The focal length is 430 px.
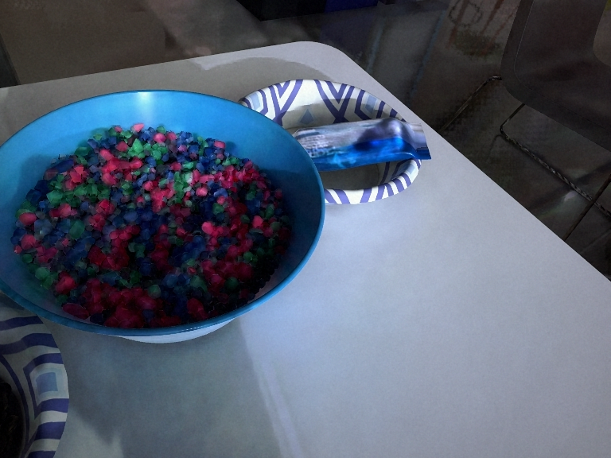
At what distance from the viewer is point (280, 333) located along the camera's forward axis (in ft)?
0.848

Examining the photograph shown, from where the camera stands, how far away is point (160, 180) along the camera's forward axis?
27.0 centimetres

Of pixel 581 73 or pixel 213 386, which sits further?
pixel 581 73

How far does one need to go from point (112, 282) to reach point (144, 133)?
112 millimetres

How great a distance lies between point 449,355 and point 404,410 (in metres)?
0.049

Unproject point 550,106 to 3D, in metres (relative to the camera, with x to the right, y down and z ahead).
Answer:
(0.661, -0.331, 1.164)

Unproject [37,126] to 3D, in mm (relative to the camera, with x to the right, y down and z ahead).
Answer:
(-151, -58, 244)

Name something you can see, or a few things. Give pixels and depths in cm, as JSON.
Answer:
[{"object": "dark furniture", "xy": [532, 61], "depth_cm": 128.4}, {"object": "blue bowl", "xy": [68, 133], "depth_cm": 26.0}]

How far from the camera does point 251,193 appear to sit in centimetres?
27.7

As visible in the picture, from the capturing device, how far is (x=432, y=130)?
42.5 centimetres

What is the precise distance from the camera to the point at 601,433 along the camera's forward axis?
251 millimetres

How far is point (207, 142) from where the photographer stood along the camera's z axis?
29.7cm

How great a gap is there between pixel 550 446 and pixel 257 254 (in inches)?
7.72

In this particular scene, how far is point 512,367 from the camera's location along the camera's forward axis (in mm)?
269

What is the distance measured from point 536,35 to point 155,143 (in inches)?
51.99

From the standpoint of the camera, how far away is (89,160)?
0.858ft

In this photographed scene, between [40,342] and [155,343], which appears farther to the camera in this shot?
[155,343]

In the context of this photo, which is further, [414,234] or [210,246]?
[414,234]
